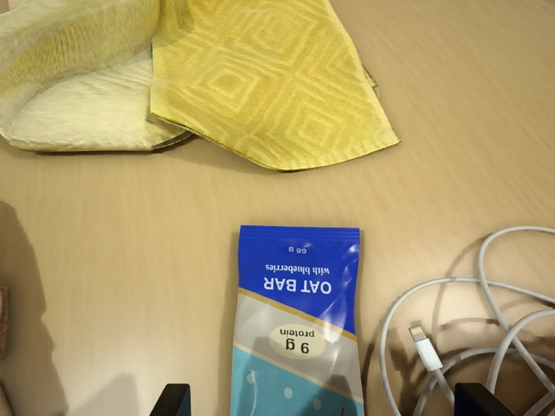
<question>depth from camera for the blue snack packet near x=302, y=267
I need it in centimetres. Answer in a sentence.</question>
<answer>The range from the camera to the blue snack packet near x=302, y=267 is 15.0 centimetres.</answer>
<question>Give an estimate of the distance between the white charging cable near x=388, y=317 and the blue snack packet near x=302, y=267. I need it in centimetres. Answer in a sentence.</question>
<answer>The distance of the white charging cable near x=388, y=317 from the blue snack packet near x=302, y=267 is about 5.7 centimetres.</answer>
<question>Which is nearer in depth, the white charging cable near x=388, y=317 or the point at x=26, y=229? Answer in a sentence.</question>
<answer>Weighing the white charging cable near x=388, y=317 against the point at x=26, y=229 for camera distance, the nearer is the white charging cable near x=388, y=317.</answer>
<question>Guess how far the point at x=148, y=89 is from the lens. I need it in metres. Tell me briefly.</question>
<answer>The point at x=148, y=89 is at a depth of 0.196 metres.</answer>
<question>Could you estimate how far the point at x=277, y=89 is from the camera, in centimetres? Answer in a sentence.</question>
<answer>Relative to the camera, the point at x=277, y=89 sits at a depth of 21.6 centimetres.</answer>
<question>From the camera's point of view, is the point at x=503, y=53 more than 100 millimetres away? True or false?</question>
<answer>true</answer>
